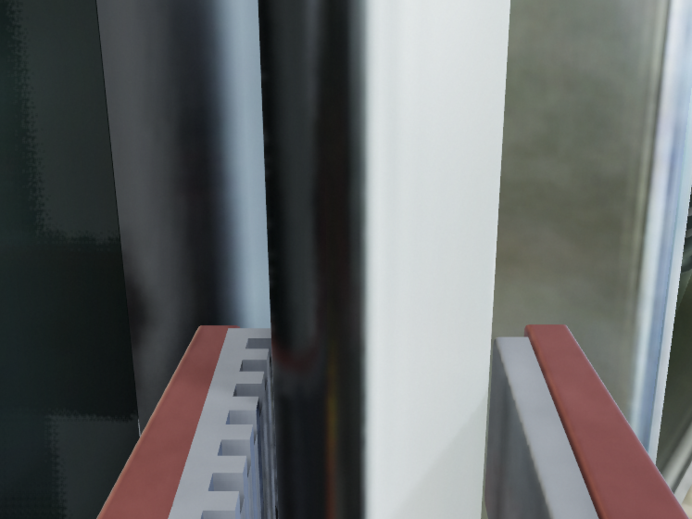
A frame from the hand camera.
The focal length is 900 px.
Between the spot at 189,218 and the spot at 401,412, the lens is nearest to the spot at 401,412.
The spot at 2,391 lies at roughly 83 millimeters from the camera.
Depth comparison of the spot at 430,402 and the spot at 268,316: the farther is the spot at 268,316.
